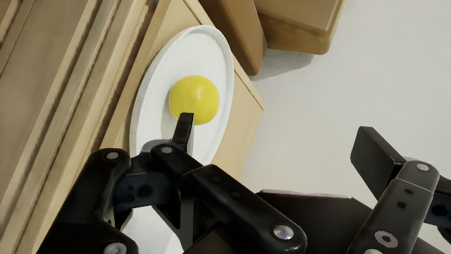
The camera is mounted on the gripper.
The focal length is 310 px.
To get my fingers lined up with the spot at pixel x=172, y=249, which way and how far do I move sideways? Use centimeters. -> Left by 10 cm.
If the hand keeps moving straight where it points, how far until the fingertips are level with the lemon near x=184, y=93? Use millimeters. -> 204 mm.
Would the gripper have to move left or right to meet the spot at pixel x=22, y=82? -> Left.
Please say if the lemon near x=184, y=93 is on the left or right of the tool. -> Left.
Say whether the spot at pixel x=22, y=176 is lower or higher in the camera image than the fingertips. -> Lower.
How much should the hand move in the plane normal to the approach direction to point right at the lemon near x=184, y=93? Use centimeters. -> Left by 8 cm; down by 5 cm.
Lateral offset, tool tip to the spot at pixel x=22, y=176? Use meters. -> Left by 0.27 m.
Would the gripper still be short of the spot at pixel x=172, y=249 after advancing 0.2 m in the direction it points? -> No.
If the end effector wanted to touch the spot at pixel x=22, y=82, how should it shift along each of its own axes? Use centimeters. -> Left by 29 cm; down by 4 cm; forward by 22 cm.
